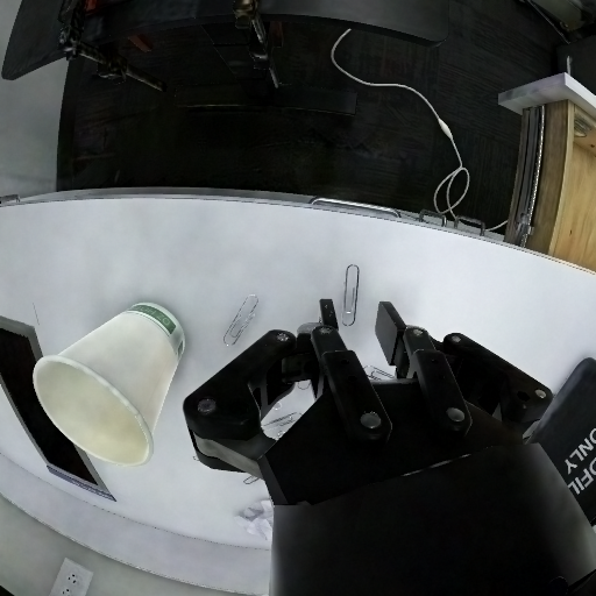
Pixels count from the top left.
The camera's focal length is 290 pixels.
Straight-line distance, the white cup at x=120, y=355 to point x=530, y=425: 198 millimetres.
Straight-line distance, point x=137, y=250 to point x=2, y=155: 1022 millimetres.
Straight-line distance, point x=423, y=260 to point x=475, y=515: 191 millimetres.
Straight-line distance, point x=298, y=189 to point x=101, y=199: 861 millimetres.
